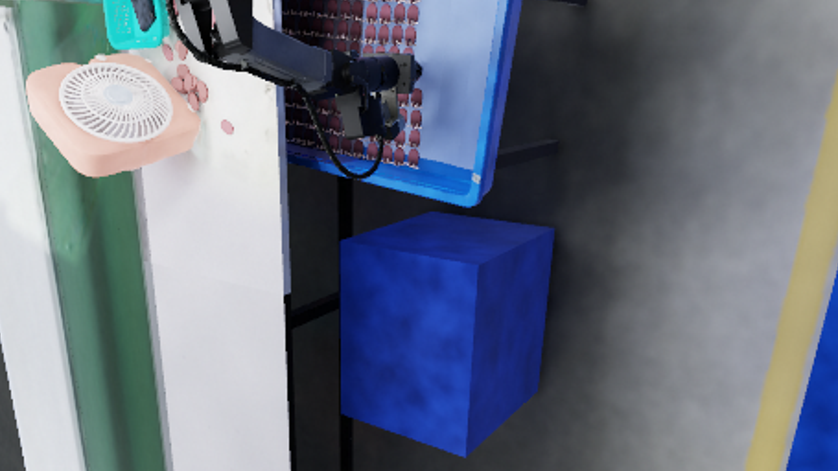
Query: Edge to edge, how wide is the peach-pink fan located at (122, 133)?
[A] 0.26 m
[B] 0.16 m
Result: A
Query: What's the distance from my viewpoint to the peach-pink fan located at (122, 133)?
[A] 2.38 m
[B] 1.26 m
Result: B
